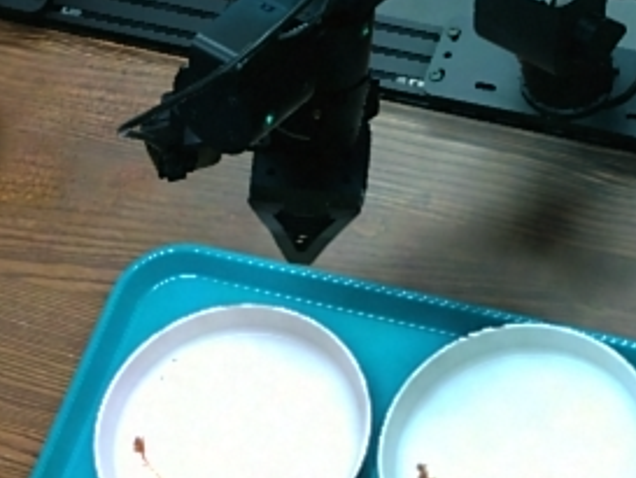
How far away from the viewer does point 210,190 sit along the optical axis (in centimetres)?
183.1

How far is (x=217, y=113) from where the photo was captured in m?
1.40

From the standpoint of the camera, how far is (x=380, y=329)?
5.721ft

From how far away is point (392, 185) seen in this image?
1.81 m

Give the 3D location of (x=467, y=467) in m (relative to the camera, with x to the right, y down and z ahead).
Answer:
(0.097, 0.148, 1.676)

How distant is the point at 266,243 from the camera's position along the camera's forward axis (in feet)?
5.90

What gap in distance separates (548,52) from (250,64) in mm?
343

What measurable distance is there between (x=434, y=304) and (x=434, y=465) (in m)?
0.11

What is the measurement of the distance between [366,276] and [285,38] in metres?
0.40

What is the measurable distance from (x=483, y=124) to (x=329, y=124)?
358 millimetres

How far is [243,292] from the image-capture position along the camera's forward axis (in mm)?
1778

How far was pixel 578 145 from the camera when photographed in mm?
1795

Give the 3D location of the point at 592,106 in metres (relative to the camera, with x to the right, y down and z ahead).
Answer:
(0.189, -0.091, 1.765)

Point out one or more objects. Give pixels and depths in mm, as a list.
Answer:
- pinkish white plate [234, 444]: 1715 mm

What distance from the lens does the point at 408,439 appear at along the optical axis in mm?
1693
